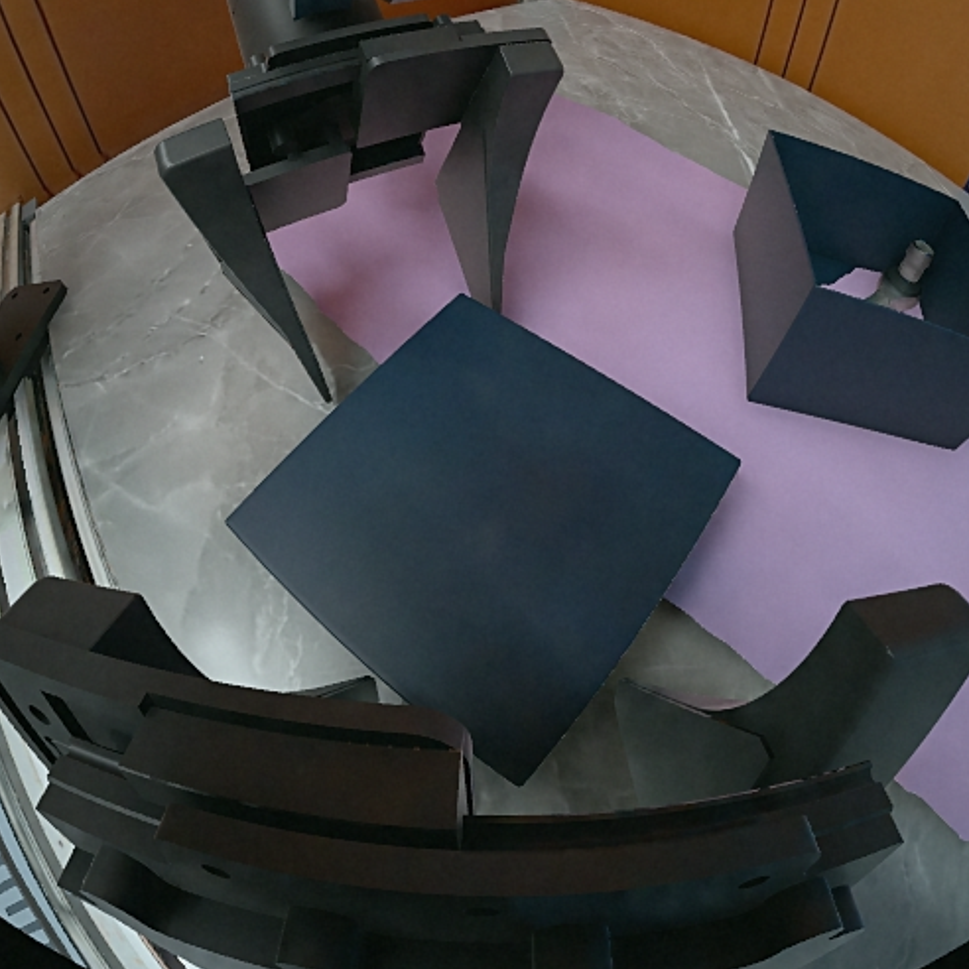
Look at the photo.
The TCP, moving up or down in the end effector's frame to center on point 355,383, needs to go 0.062 m up.
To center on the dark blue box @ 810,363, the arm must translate right.
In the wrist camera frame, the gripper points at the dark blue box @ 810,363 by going up.
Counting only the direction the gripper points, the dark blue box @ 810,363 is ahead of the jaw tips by 0.078 m.
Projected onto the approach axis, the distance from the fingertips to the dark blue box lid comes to 0.042 m.
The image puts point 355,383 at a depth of 0.229 m.
